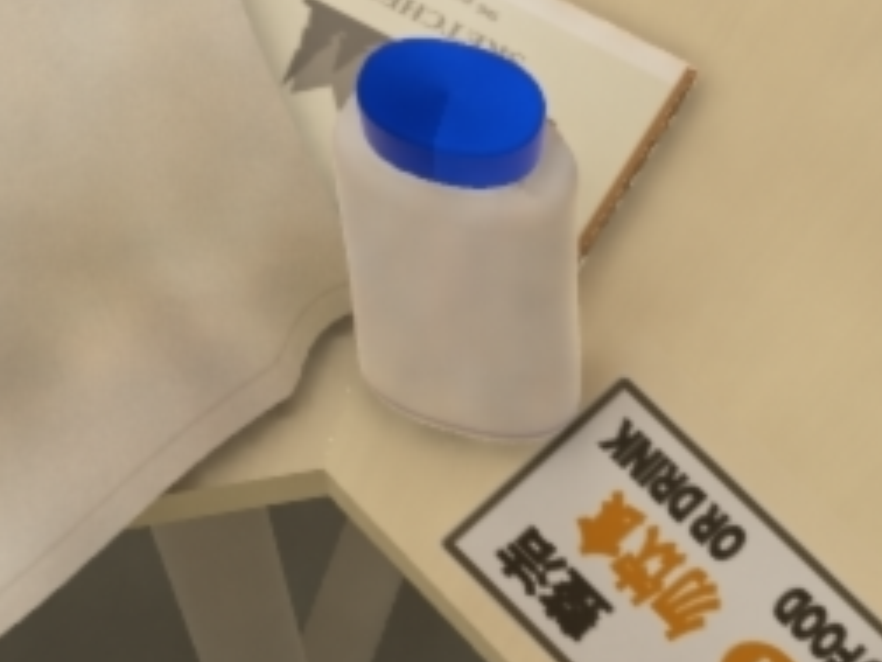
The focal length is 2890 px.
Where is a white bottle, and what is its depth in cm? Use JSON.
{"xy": [509, 352], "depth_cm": 86.5}
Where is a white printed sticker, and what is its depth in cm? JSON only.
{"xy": [670, 565], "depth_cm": 92.5}
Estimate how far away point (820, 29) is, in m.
1.02
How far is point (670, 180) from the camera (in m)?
0.99
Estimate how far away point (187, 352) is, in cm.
92.8
